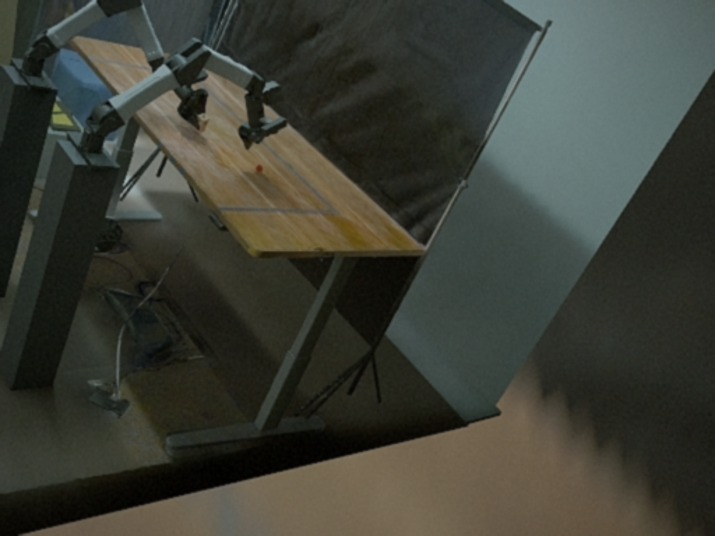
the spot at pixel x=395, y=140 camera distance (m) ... 2.86
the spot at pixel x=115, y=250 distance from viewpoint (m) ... 3.54
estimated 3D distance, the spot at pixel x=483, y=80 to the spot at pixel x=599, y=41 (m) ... 1.04
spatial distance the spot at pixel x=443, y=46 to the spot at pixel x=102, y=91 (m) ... 2.12
